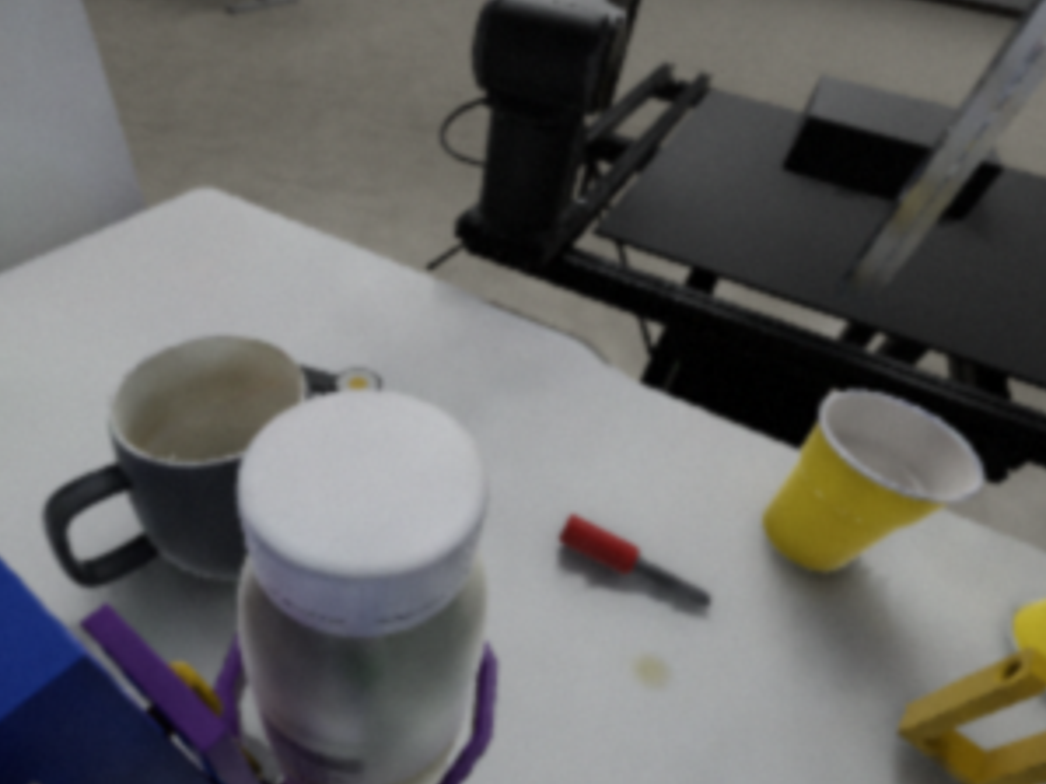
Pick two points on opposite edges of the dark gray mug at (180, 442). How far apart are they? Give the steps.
Actual span ≈ 11.5 cm
Endpoints: (129, 573), (222, 336)
Span in pixels = √((222 - 129)² + (573 - 336)²) = 255 px
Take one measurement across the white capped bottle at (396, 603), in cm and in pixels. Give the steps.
Actual span ≈ 4.4 cm
Endpoints: (238, 603), (485, 603)
Span in pixels = 485 - 238 = 247 px
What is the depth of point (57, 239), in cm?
47.7
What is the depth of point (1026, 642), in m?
0.294
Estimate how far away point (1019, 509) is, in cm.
144.3
